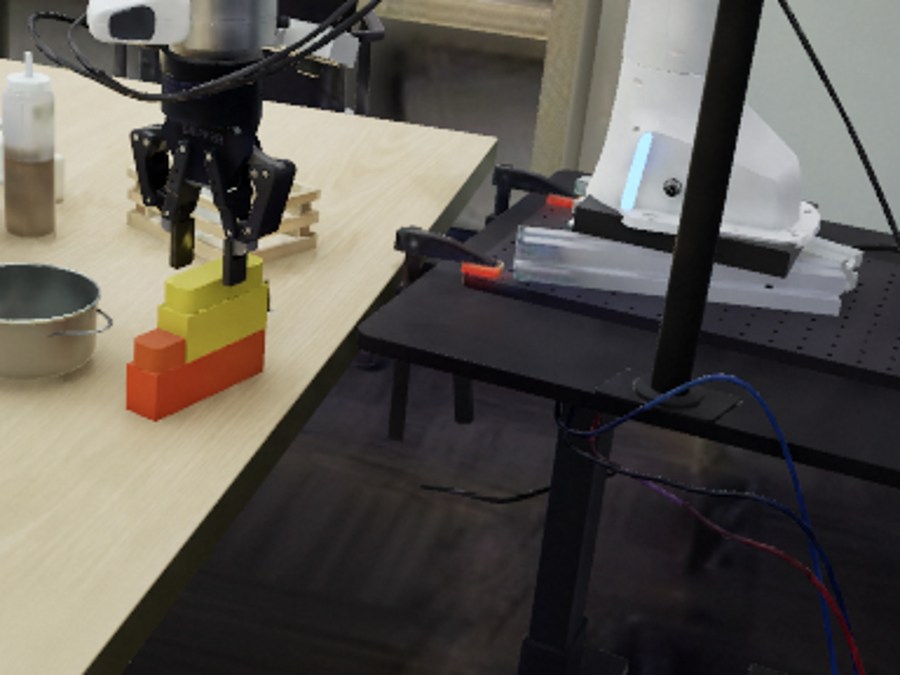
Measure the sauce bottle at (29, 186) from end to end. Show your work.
True size ≈ 14.0 cm
Edges: (29, 94), (29, 239)
Size in pixels = 239 - 94 = 145 px
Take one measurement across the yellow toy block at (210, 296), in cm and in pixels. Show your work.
True size ≈ 6.6 cm
Edges: (198, 267), (231, 344)
Size in pixels = √((231 - 198)² + (344 - 267)²) = 84 px
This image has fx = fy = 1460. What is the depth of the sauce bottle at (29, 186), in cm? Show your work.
Distance from the camera = focal length × true size / size in pixels = 1460 × 14.0 / 145 = 141.0 cm
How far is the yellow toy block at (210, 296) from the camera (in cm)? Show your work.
Distance from the camera = focal length × true size / size in pixels = 1460 × 6.6 / 84 = 114.7 cm
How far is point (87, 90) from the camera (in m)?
1.911
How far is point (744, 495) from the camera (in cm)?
111.2
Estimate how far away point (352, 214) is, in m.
1.552
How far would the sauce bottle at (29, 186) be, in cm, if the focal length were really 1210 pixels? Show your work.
Distance from the camera = focal length × true size / size in pixels = 1210 × 14.0 / 145 = 116.8 cm
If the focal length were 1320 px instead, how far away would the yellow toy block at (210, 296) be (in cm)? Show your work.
Distance from the camera = focal length × true size / size in pixels = 1320 × 6.6 / 84 = 103.7 cm
